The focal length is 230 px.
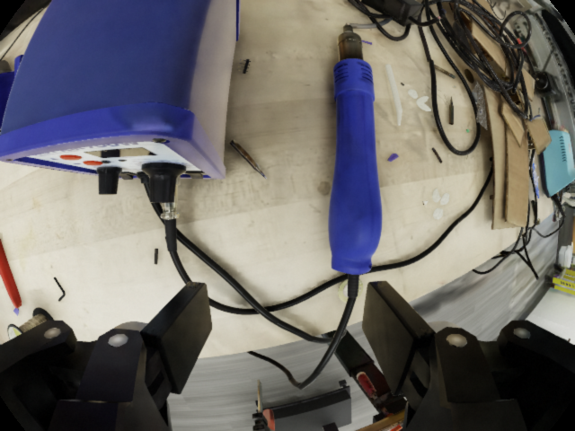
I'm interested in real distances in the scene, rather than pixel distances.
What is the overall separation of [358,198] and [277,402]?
1.67m

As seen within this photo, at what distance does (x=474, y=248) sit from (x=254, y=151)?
314mm

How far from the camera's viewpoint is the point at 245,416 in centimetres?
119.3

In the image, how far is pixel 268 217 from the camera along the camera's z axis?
198mm

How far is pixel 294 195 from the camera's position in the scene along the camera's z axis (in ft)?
0.66

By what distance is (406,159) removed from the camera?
0.22 m

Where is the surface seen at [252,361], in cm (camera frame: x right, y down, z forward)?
(-20.7, 85.1, 117.1)

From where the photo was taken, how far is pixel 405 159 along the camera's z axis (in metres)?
0.22

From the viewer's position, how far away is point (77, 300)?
0.17 meters

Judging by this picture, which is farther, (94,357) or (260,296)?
(260,296)

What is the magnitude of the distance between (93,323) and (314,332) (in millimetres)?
240

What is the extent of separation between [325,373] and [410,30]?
1.66 m

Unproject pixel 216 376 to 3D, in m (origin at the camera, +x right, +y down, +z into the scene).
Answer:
(-0.427, 0.977, 1.139)

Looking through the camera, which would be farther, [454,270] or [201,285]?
[454,270]

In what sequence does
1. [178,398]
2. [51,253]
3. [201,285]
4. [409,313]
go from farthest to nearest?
1. [178,398]
2. [51,253]
3. [201,285]
4. [409,313]

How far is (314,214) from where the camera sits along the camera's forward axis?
0.21 meters

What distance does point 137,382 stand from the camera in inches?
1.09
